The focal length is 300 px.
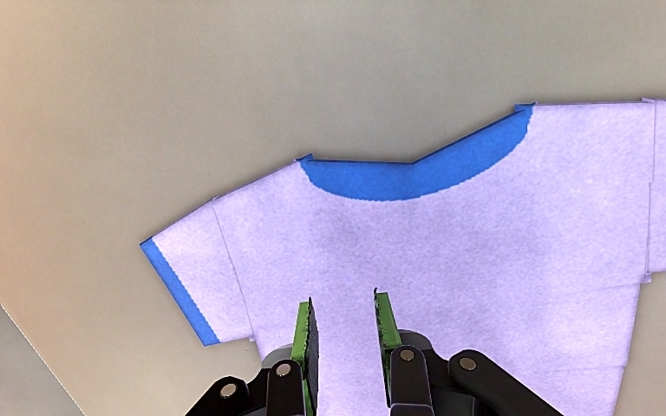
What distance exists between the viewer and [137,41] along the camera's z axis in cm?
19.3

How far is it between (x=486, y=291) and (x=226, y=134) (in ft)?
0.740

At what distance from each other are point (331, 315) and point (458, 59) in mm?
206

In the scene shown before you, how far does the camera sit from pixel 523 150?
19.8cm

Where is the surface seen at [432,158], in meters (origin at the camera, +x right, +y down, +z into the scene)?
(0.067, -0.033, 0.202)

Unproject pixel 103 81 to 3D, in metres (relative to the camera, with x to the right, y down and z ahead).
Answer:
(-0.154, -0.085, 0.202)

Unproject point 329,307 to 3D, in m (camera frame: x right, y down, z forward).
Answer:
(-0.003, 0.081, 0.245)

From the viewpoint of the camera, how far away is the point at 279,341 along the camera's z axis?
0.256 m

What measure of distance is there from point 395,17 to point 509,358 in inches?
10.79

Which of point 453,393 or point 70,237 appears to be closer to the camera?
point 453,393

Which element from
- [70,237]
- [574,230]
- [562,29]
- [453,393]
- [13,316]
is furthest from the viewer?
[13,316]

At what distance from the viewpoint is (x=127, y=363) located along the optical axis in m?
0.283

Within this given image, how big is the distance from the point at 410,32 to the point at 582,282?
8.64 inches

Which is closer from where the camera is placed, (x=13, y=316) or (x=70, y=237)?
(x=70, y=237)

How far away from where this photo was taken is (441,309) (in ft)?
0.789

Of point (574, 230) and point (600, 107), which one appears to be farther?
point (574, 230)

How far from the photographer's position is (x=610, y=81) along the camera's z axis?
0.611ft

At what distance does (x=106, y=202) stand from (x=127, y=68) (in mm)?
101

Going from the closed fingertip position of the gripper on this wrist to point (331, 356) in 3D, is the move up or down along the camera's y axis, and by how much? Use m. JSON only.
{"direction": "down", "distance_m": 0.076}

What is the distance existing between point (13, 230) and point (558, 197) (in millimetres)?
415

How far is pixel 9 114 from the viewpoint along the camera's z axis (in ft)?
0.696

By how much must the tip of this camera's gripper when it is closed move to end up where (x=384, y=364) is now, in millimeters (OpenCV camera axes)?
(12, 2, -46)

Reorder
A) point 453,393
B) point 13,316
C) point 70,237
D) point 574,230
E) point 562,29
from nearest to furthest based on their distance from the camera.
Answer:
point 453,393
point 562,29
point 574,230
point 70,237
point 13,316

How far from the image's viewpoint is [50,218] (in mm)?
237

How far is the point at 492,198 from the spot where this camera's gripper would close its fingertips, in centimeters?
13.3

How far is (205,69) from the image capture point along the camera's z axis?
196 mm

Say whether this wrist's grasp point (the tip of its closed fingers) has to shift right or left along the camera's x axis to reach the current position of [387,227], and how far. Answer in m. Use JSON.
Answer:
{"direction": "right", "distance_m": 0.034}
